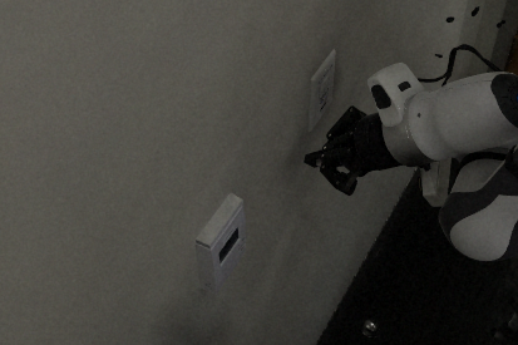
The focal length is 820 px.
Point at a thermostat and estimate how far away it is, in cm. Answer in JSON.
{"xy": [212, 260], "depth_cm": 102.1}
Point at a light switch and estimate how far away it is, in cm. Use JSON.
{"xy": [326, 80], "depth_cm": 122.7}
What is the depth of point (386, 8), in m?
1.411
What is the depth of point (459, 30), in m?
2.163
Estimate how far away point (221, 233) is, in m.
1.022
